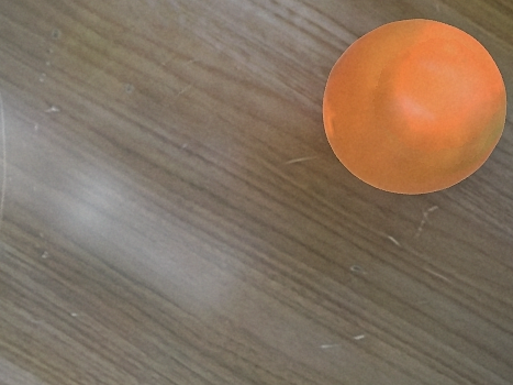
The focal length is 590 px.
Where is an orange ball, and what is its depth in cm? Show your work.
Location: (398, 80)
Endpoints: (323, 106), (506, 106)
Size in pixels = 506 - 323 = 183 px
Actual size ~ 7.2 cm
Distance from the camera = focal length * actual size / size in pixels = 590 * 7.2 / 183 = 23.2 cm
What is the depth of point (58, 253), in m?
0.302
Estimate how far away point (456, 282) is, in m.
0.310
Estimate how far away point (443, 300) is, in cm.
31.0
